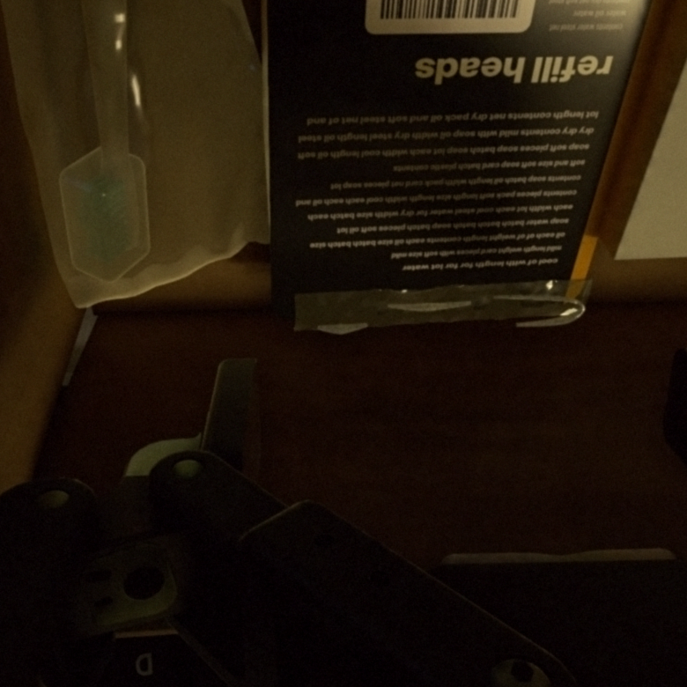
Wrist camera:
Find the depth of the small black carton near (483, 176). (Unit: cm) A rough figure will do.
18 cm

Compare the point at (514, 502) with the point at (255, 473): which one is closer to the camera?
The point at (255, 473)

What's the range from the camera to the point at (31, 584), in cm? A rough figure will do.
9 cm

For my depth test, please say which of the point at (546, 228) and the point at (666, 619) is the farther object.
The point at (546, 228)

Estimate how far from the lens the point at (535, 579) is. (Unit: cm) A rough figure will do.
10 cm

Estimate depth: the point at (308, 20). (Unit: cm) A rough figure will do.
15 cm

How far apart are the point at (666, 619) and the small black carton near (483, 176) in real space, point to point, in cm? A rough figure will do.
11 cm

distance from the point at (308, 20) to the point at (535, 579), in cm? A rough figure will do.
11 cm

